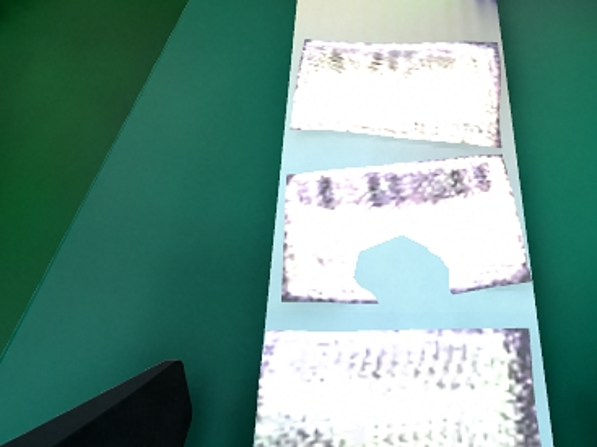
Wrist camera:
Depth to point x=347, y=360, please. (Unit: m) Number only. 0.10
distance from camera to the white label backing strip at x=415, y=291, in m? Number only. 0.10
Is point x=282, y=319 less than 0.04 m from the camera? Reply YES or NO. NO
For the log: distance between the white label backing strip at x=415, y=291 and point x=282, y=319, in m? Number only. 0.03
